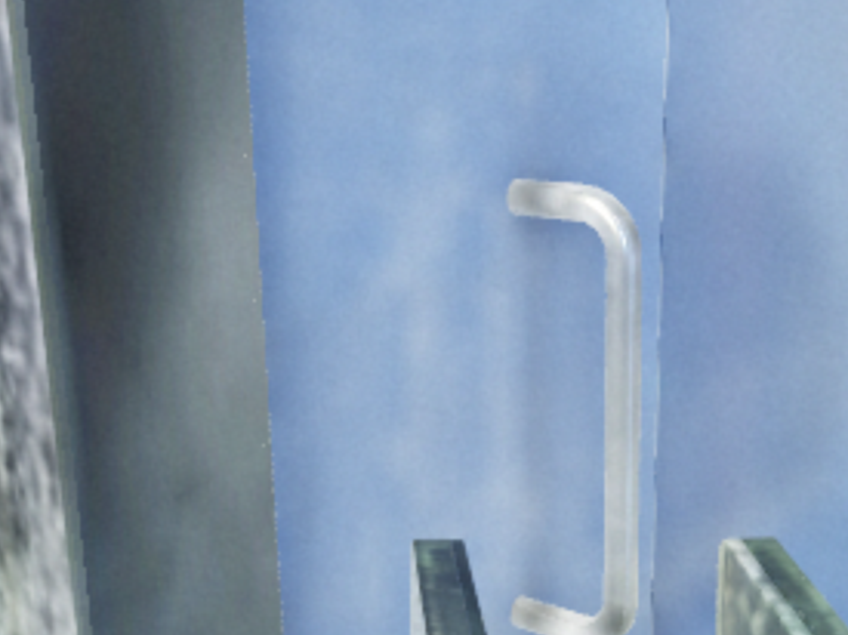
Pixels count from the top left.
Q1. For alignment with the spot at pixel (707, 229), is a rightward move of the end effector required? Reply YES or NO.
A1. YES

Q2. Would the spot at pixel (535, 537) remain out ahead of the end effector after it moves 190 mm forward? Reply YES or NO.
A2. NO

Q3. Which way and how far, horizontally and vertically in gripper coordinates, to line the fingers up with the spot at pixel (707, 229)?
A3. Right by 7.0 cm, up by 1.6 cm

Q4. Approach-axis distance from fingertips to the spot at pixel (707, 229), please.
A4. Around 20.9 cm

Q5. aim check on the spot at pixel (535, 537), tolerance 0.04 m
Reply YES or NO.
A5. NO

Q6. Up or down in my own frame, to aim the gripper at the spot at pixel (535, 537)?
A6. Down

